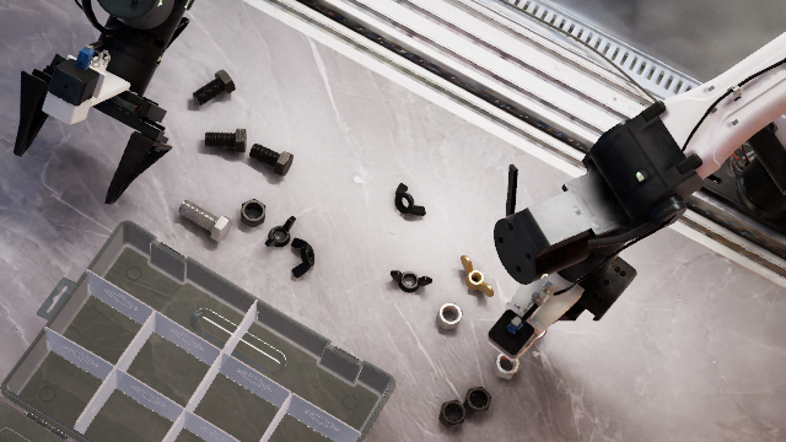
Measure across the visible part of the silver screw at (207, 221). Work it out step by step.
Real span ≈ 5.3 cm
Opposite edges: (179, 207), (228, 232)
Apparent span = sqrt((228 - 179)^2 + (232 - 207)^2) = 55 px
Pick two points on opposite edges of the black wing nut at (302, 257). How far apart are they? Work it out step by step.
Real span ≈ 3.6 cm
Opposite edges: (302, 239), (302, 274)
Apparent span = 274 - 239 = 35 px
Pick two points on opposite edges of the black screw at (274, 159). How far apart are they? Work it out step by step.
Real span ≈ 4.3 cm
Opposite edges: (250, 150), (290, 166)
Apparent span = sqrt((290 - 250)^2 + (166 - 150)^2) = 43 px
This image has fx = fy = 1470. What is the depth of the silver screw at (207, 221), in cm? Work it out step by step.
Depth = focal length * real span / apparent span = 1470 * 5.3 / 55 = 141.7 cm
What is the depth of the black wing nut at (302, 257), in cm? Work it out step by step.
Depth = focal length * real span / apparent span = 1470 * 3.6 / 35 = 151.2 cm
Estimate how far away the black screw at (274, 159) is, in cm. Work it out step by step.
Depth = focal length * real span / apparent span = 1470 * 4.3 / 43 = 147.0 cm
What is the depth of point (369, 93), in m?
1.52
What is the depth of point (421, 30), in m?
1.56
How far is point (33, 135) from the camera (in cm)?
137.5
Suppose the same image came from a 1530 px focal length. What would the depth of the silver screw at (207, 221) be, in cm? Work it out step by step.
Depth = focal length * real span / apparent span = 1530 * 5.3 / 55 = 147.4 cm
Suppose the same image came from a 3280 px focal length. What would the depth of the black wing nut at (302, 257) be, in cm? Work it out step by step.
Depth = focal length * real span / apparent span = 3280 * 3.6 / 35 = 337.4 cm
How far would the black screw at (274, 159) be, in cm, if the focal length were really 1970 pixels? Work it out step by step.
Depth = focal length * real span / apparent span = 1970 * 4.3 / 43 = 197.0 cm
